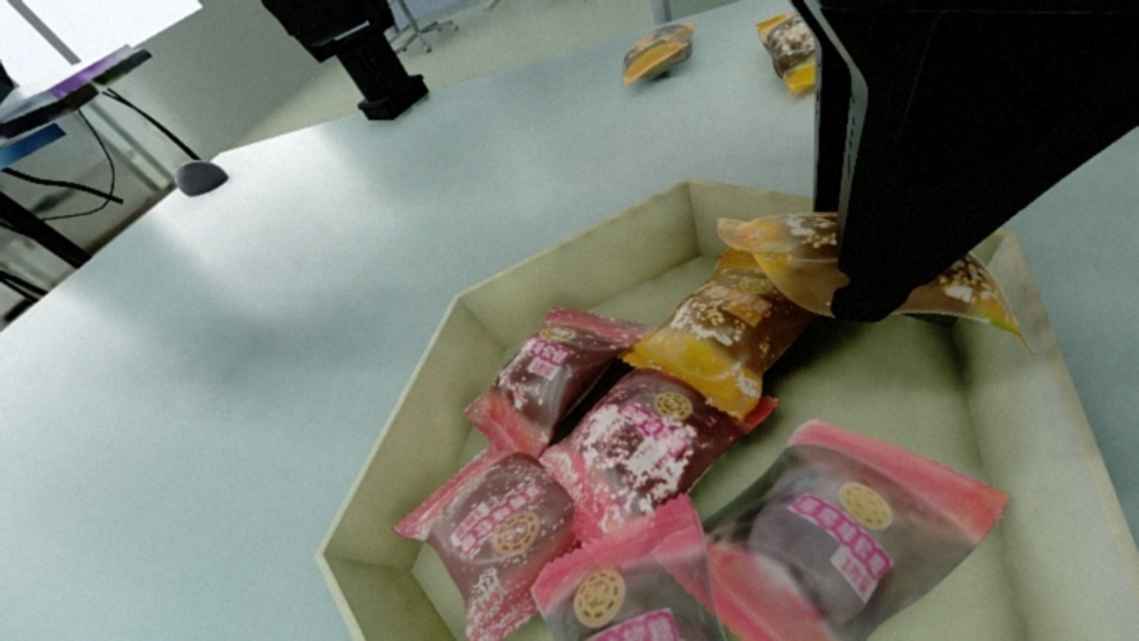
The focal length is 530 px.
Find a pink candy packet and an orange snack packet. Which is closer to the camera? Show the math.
Pink candy packet: pixel (502, 539), depth ≈ 14.9 cm
Orange snack packet: pixel (789, 266), depth ≈ 11.7 cm
Compare the depths: 11.7 < 14.9
Closer: orange snack packet
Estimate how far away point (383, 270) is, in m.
0.36
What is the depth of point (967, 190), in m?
0.09
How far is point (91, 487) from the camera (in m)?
0.32
